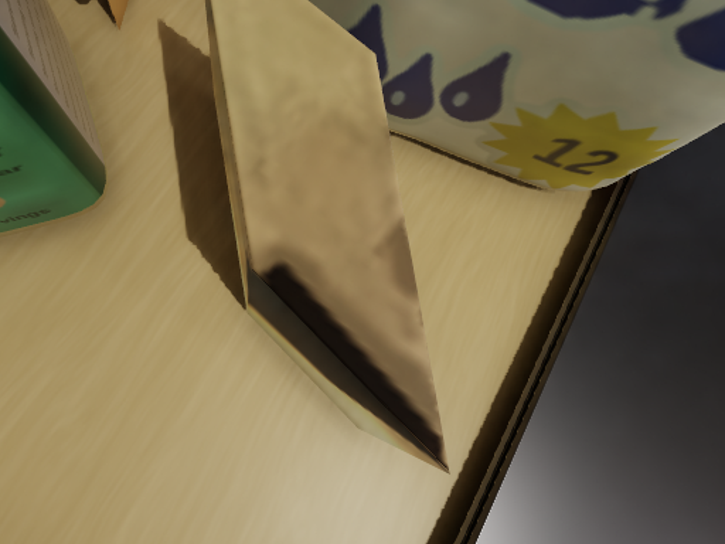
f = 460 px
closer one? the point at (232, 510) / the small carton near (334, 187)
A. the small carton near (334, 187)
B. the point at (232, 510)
A.
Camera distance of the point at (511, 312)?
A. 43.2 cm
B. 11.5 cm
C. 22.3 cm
C.
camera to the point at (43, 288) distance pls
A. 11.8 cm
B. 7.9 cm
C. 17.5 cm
C.
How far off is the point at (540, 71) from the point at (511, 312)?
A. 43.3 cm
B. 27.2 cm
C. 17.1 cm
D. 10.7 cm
D.
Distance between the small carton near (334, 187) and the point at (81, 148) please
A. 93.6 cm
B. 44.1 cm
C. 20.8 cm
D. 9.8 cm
D.
